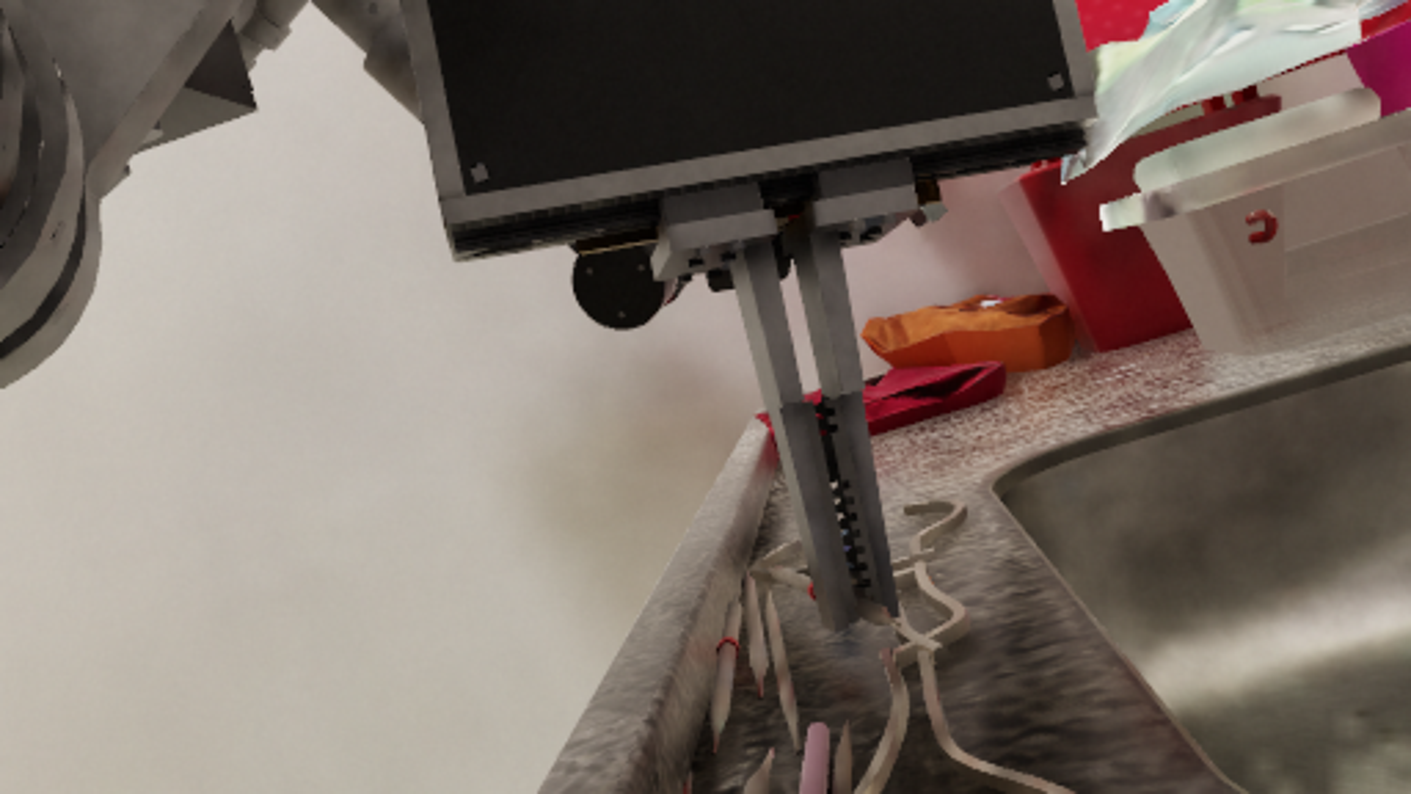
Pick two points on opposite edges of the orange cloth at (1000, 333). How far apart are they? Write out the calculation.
Physical span ~ 15.2 cm
Opposite edges: (865, 339), (1074, 331)
Span in pixels = sqrt((1074 - 865)**2 + (339 - 331)**2) = 209 px
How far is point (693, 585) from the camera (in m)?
0.37
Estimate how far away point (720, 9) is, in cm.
28.4
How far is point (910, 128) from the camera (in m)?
0.29
